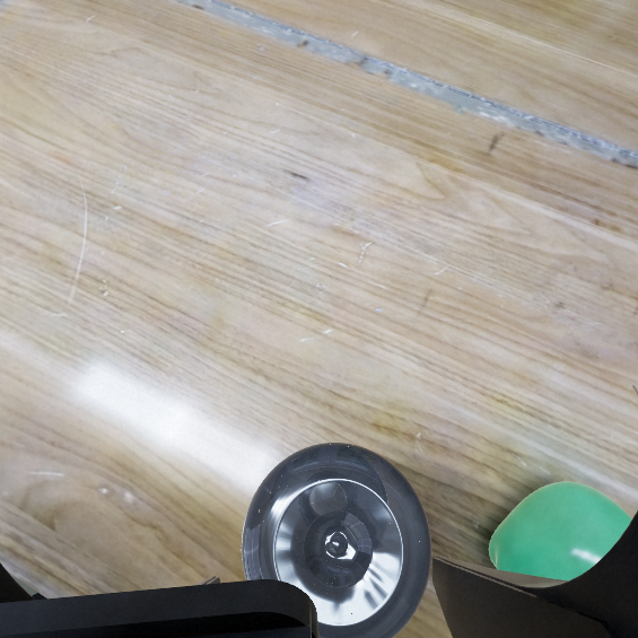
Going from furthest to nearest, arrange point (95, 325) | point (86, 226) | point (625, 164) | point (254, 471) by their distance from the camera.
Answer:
point (625, 164), point (86, 226), point (95, 325), point (254, 471)

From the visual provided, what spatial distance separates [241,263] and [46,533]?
8.45 inches

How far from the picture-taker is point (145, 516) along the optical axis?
0.827 ft

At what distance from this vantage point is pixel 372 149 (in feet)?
1.109

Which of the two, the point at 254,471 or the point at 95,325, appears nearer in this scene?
the point at 254,471

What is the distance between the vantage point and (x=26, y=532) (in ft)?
0.816

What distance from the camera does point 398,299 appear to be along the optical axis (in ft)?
0.975

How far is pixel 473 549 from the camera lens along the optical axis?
24.8cm

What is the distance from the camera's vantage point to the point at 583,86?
36.0 cm

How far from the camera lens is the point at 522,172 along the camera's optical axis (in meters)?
0.332

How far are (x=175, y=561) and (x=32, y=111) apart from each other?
38.2 cm

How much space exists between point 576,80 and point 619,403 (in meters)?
0.286

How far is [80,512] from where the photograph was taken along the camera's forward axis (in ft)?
0.828

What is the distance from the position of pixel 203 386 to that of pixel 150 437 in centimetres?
4.7

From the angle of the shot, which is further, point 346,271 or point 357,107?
point 357,107

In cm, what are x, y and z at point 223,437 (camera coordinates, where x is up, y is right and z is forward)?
(-7.9, -6.4, 26.7)

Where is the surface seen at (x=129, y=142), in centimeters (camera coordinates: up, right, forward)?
(14.9, -16.1, 33.9)

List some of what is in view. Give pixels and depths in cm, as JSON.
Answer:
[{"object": "translucent grey bottle", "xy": [316, 509], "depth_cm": 12.8}]
